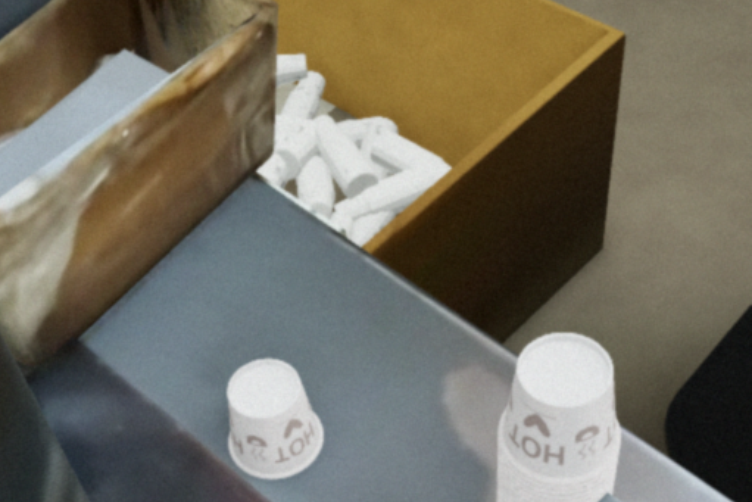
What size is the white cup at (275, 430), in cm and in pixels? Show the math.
Real size: about 5.8 cm
Endpoints: (273, 359), (277, 478)
Apparent size = sqrt((277 - 273)^2 + (478 - 359)^2) = 119 px
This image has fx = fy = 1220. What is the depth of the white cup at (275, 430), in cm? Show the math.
Distance = focal length * real size / apparent size = 1220 * 5.8 / 119 = 59.5 cm
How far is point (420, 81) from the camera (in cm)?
159.7
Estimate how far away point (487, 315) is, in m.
1.412
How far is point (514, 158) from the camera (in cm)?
126.1
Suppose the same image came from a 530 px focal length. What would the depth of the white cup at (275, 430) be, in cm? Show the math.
Distance = focal length * real size / apparent size = 530 * 5.8 / 119 = 25.8 cm
